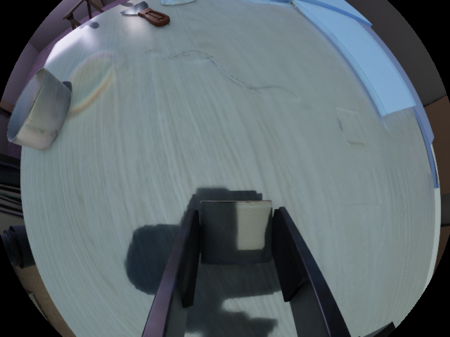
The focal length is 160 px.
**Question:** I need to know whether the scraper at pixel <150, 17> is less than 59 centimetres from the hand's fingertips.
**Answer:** Yes.

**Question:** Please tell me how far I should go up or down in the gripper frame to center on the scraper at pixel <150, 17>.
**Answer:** Up: 24.9 centimetres.

